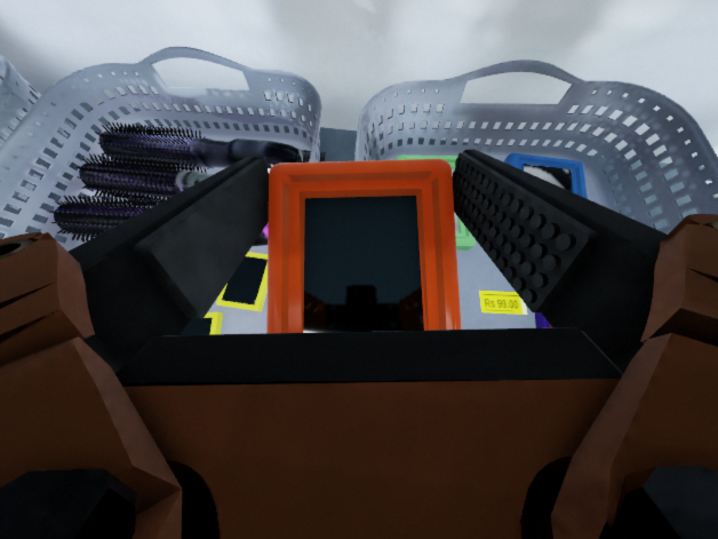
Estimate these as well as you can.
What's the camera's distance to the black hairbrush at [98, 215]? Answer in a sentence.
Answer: Its depth is about 197 millimeters.
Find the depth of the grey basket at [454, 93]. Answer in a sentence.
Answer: It's about 197 millimeters away.
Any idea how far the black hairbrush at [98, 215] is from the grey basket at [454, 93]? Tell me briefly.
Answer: Just about 336 millimeters.
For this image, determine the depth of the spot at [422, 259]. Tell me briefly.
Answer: 87 millimeters or so.
